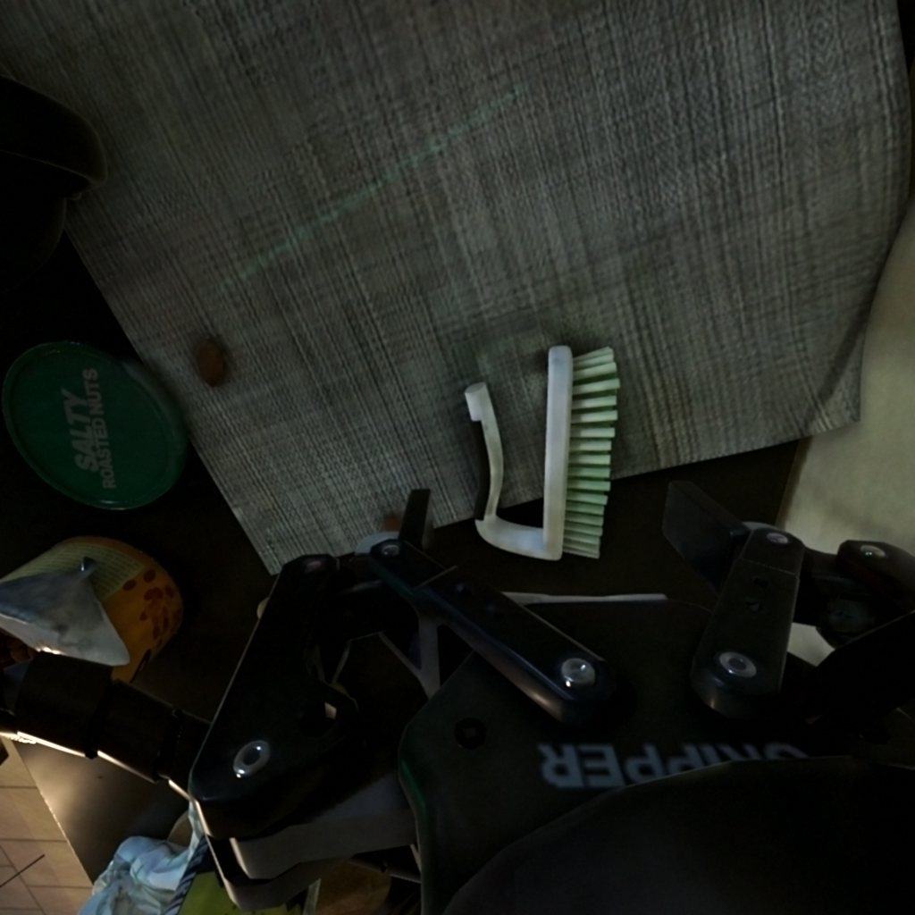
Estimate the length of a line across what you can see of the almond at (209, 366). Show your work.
Real span ≈ 2.0 cm
Edges: (202, 343), (216, 385)
Span in the image = √((216 - 202)² + (385 - 343)²) = 44 px
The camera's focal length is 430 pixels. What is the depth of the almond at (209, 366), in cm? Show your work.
Depth = focal length · real span / span in the image = 430 · 2.0 / 44 = 19.5 cm
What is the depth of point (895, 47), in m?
0.157
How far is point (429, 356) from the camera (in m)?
0.204
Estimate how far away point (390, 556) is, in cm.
10.8
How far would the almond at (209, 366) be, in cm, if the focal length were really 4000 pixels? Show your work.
Depth = focal length · real span / span in the image = 4000 · 2.0 / 44 = 181.8 cm
